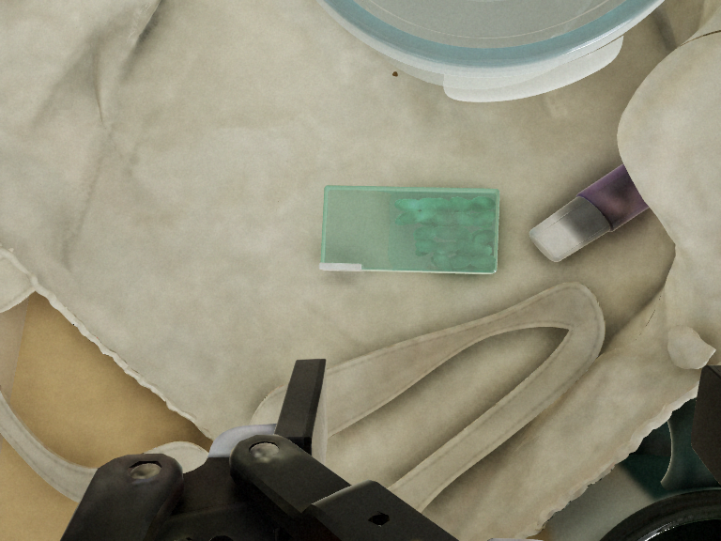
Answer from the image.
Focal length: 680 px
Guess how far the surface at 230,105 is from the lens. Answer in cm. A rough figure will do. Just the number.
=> 31
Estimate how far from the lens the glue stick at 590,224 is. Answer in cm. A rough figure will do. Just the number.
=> 28
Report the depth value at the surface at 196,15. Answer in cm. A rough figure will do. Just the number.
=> 32
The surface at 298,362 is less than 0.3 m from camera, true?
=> Yes.
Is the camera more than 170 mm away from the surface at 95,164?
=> Yes.
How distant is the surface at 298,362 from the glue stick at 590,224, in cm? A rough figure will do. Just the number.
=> 17
